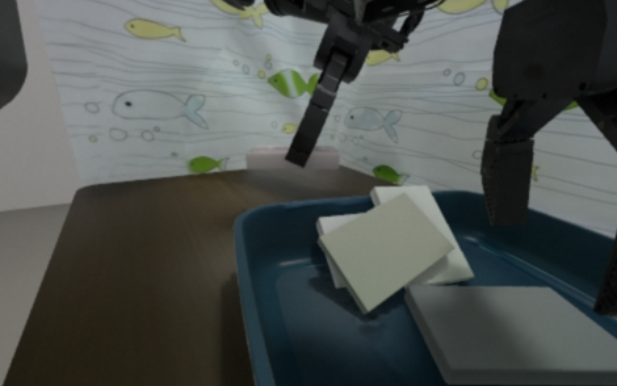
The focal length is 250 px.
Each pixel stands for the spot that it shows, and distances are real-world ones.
Point (359, 206) is how far from point (555, 359)?
Answer:
198mm
Point (7, 284) is how far from the pale grey-green box at (364, 250)?
Answer:
1829mm
Point (166, 42) is how far from point (527, 381)?
Answer:
672mm
